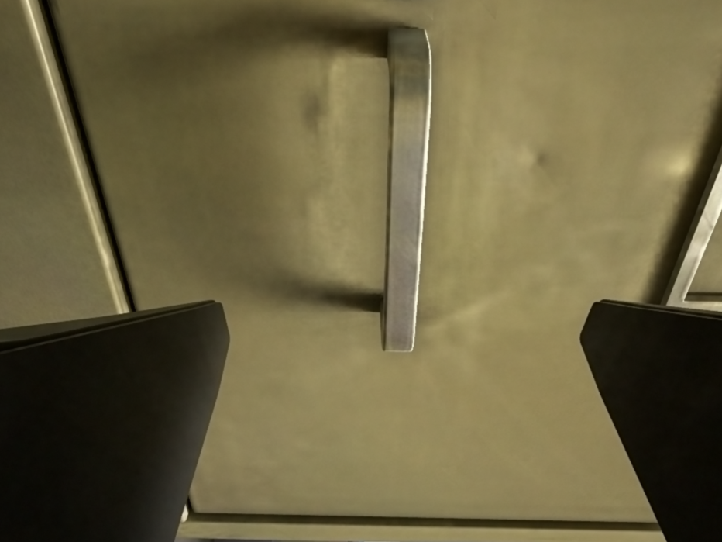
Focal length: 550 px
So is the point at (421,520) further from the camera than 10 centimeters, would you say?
Yes.

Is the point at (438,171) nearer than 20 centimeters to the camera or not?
Yes.

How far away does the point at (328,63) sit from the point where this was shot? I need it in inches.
5.9 inches.

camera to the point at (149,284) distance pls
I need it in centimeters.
19.2 centimeters.

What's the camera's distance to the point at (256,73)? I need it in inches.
5.9 inches.

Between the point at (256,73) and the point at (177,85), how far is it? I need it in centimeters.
2.3 centimeters.

